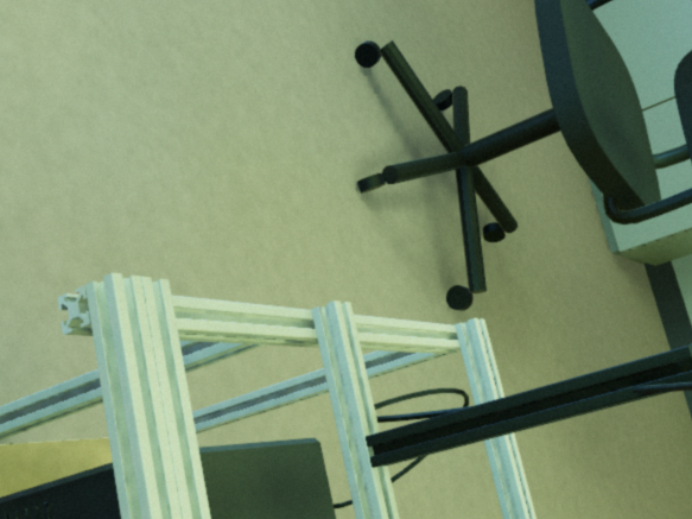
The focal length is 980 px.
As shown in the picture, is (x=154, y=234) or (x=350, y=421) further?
(x=154, y=234)

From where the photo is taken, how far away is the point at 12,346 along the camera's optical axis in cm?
116.7

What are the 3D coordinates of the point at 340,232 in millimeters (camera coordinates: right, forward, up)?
(-12, 1904, 53)

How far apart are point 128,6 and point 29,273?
55.4cm

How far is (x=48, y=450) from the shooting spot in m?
0.945

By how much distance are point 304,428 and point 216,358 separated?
98.1 cm

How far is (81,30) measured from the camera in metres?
1.460

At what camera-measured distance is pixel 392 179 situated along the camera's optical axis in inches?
78.56

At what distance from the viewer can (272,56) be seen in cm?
190.9

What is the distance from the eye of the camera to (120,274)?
0.480 meters

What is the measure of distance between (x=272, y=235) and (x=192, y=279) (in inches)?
9.95

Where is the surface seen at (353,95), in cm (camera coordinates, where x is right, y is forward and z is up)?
(1.6, 214.8, 36.0)

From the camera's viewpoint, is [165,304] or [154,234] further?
[154,234]

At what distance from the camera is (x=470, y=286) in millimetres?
2165

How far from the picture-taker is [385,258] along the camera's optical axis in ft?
6.639

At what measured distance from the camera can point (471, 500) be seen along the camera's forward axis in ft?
6.537

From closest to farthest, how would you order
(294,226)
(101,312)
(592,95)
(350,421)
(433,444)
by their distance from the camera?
(101,312)
(433,444)
(350,421)
(294,226)
(592,95)

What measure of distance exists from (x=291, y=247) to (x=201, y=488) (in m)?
1.271

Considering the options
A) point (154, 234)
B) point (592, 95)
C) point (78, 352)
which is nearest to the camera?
point (78, 352)

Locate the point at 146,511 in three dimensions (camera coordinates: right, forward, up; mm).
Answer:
(-91, 448, -115)

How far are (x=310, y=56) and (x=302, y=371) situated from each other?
72.9 centimetres

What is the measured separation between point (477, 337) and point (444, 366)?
1292mm

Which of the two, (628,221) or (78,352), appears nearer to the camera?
(78,352)
